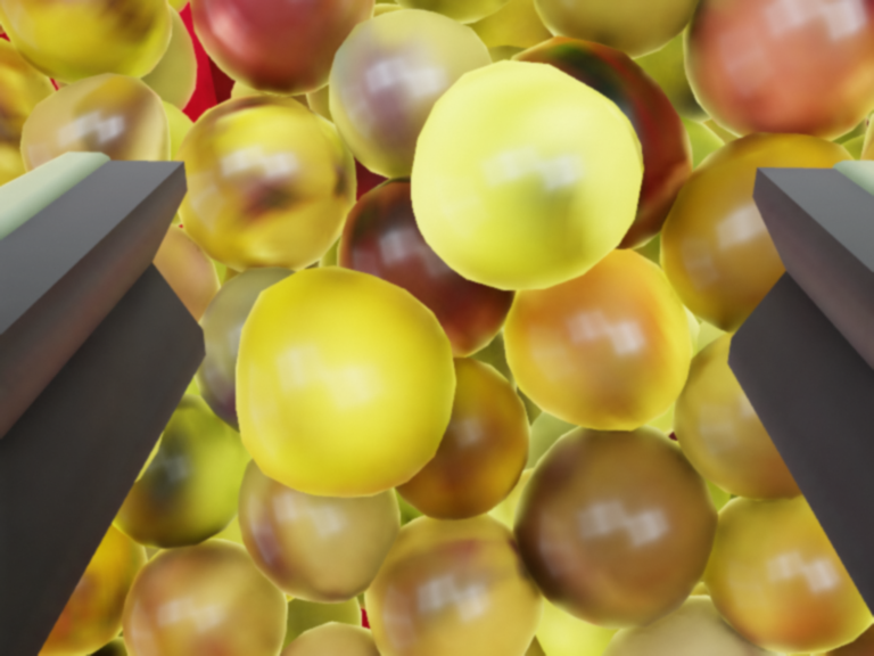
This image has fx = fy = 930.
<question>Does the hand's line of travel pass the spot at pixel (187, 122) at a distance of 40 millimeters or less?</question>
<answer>nope</answer>
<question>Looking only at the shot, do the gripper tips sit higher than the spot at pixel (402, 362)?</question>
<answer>yep</answer>
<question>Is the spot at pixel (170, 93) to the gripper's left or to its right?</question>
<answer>left</answer>
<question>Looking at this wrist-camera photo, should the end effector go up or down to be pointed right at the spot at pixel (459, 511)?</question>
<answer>down</answer>
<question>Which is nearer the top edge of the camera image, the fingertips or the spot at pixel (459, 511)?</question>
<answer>the fingertips</answer>
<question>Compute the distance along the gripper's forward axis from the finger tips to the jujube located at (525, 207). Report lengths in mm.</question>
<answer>28</answer>
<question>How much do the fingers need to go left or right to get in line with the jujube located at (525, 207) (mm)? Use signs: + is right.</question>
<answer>8</answer>
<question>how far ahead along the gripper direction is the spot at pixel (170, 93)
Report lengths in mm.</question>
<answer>121</answer>
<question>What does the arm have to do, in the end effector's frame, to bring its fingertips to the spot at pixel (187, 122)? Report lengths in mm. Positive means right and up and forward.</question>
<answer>(-63, -12, 118)</answer>
